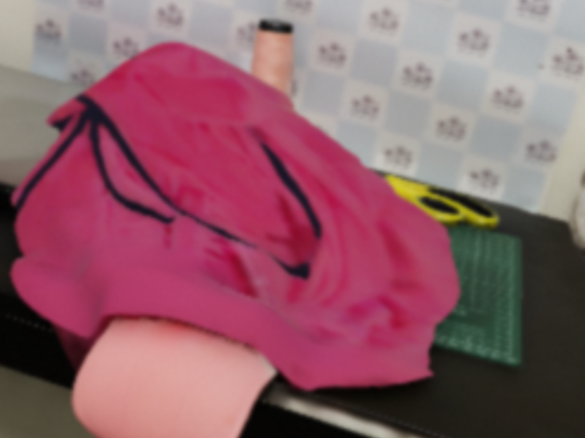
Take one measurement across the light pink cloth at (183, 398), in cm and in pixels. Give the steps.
Actual size ≈ 9.9 cm
Opposite edges: (90, 352), (242, 428)
Size in pixels = √((242 − 90)² + (428 − 352)²) = 170 px
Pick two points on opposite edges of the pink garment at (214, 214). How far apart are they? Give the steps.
Actual size ≈ 31.5 cm
Opposite edges: (11, 201), (445, 229)
Size in pixels = √((445 − 11)² + (229 − 201)²) = 435 px
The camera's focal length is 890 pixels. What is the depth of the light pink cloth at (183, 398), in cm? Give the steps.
Depth = focal length × actual size ÷ size in pixels = 890 × 9.9 ÷ 170 = 51.8 cm
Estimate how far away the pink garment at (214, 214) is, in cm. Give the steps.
Depth = focal length × actual size ÷ size in pixels = 890 × 31.5 ÷ 435 = 64.4 cm
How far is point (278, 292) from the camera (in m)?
0.587
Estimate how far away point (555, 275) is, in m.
0.749
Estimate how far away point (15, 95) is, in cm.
84.1
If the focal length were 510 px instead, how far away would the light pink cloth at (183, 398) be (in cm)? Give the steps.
Depth = focal length × actual size ÷ size in pixels = 510 × 9.9 ÷ 170 = 29.7 cm
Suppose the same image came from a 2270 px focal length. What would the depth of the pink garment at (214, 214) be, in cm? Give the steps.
Depth = focal length × actual size ÷ size in pixels = 2270 × 31.5 ÷ 435 = 164.4 cm
